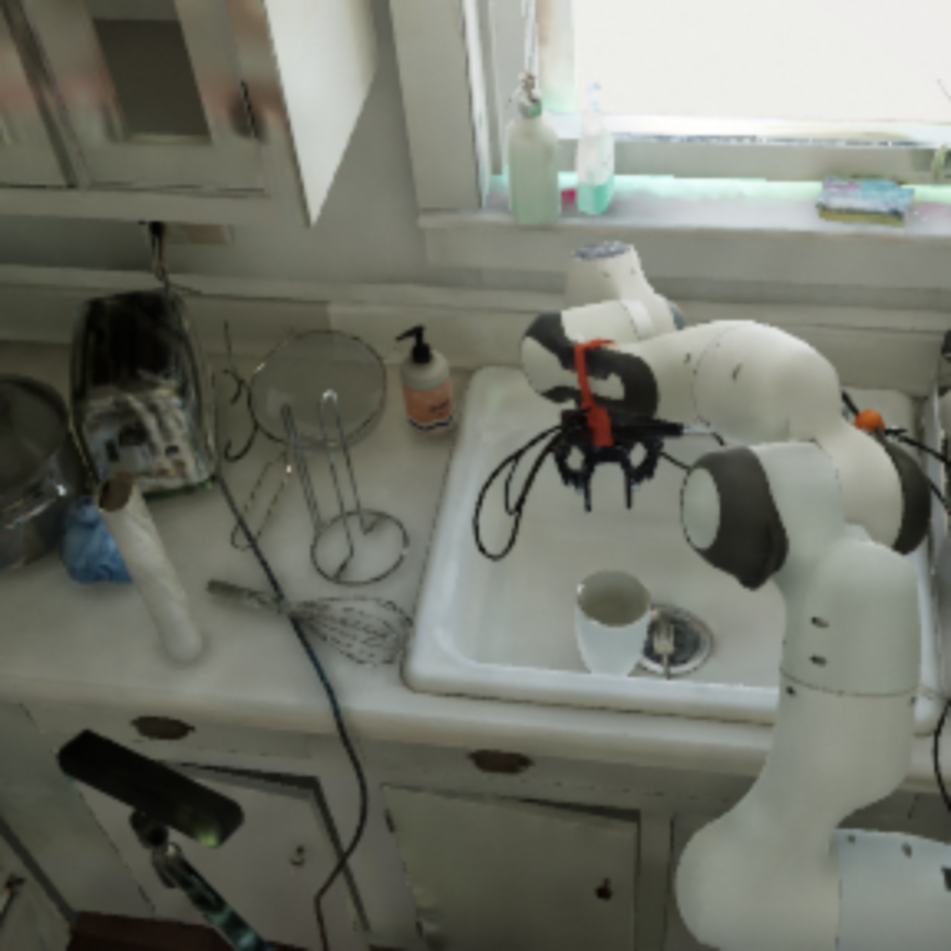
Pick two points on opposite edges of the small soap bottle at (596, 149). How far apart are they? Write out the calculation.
Real size ≈ 17.4 cm
Endpoints: (596, 83), (596, 214)
Size in pixels = 214 − 83 = 131 px
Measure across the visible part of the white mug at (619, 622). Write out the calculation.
Real size ≈ 9.1 cm
Endpoints: (577, 622), (649, 622)
Size in pixels = 649 − 577 = 72 px
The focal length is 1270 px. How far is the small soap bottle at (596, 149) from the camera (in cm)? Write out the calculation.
Distance from the camera = focal length × real size ÷ size in pixels = 1270 × 17.4 ÷ 131 = 168.7 cm
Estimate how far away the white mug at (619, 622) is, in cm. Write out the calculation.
Distance from the camera = focal length × real size ÷ size in pixels = 1270 × 9.1 ÷ 72 = 160.5 cm
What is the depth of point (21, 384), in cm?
168.7
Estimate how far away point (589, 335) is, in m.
1.352
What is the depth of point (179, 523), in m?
1.703
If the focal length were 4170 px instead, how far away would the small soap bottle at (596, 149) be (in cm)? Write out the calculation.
Distance from the camera = focal length × real size ÷ size in pixels = 4170 × 17.4 ÷ 131 = 553.9 cm
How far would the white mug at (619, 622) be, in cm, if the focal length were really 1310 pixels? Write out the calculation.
Distance from the camera = focal length × real size ÷ size in pixels = 1310 × 9.1 ÷ 72 = 165.6 cm
